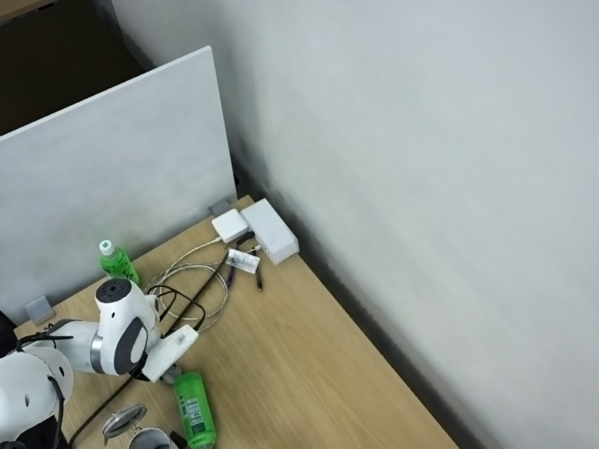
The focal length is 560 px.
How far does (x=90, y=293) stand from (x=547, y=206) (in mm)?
1193

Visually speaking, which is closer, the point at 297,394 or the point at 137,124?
the point at 137,124

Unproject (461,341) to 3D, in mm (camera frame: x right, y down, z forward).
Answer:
(360, 261, 1256)

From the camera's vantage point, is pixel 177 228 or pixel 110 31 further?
pixel 110 31

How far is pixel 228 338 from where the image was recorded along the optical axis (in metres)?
1.459

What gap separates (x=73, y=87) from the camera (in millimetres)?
1982

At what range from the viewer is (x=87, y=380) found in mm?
1403

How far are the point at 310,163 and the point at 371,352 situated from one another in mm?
507

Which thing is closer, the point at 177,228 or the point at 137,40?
the point at 177,228

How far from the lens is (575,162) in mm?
733

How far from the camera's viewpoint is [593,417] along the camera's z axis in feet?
3.238

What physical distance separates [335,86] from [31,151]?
64.5cm

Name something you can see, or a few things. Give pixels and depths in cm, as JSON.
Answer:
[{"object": "black cable", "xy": [95, 413], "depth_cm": 132.5}, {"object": "white power adapter", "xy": [228, 229], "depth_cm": 160.1}, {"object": "green tea bottle", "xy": [196, 422], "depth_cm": 127.8}, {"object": "white box", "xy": [265, 223], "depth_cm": 158.7}]

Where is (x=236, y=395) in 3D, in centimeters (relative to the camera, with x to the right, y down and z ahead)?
(-15.3, 41.8, 137.8)

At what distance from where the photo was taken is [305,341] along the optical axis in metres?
1.454

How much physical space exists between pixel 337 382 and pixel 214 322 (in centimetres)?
35.5

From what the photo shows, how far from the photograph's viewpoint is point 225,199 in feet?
5.580

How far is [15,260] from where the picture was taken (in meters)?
1.374
